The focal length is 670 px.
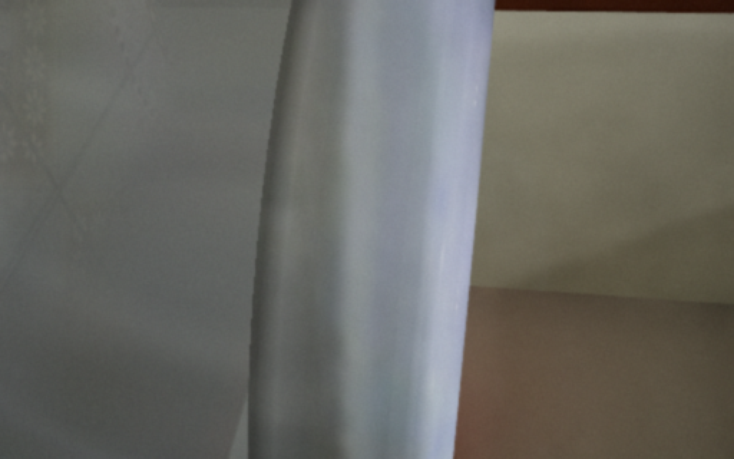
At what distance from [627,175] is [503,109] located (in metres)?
0.134

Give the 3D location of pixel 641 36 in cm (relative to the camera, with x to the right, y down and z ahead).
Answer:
(20.7, -14.6, 50.9)

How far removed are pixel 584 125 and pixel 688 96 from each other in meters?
0.083

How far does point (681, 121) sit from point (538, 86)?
123 mm

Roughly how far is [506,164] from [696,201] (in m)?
0.178

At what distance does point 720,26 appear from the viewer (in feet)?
1.624

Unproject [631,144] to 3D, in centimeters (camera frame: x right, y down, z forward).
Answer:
(22.9, -7.4, 58.4)

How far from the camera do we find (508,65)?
54.4 cm

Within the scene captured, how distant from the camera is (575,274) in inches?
28.31

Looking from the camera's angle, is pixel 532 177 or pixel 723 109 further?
pixel 532 177

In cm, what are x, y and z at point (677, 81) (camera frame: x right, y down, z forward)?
(24.5, -11.7, 53.3)

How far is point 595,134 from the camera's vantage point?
581 millimetres

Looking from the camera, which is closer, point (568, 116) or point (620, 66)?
point (620, 66)

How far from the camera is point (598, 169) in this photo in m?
0.610

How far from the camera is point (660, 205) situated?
0.631 metres

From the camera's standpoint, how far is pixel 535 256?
70.6 cm

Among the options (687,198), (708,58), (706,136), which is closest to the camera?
(708,58)

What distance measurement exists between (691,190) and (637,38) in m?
0.174

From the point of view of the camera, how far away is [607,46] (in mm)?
520

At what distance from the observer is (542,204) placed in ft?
2.135

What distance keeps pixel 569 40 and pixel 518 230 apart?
218mm

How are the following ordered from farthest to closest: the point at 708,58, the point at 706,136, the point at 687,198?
the point at 687,198 > the point at 706,136 > the point at 708,58

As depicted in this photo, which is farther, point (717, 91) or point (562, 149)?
point (562, 149)
